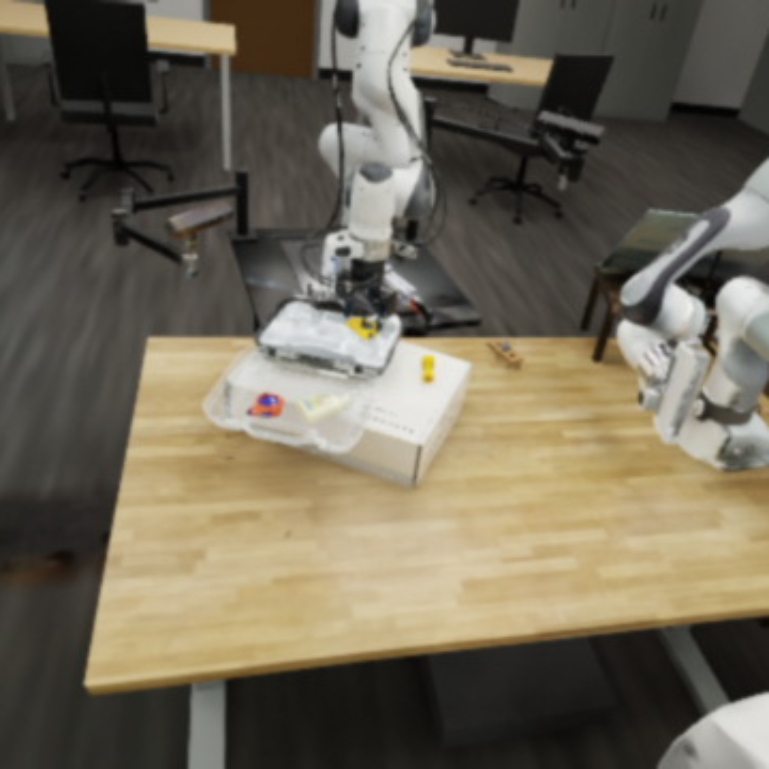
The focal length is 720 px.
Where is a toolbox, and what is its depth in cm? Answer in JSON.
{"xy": [283, 428], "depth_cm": 126.8}
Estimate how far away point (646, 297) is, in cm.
133.4
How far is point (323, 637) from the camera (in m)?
1.110
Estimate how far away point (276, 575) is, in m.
1.193
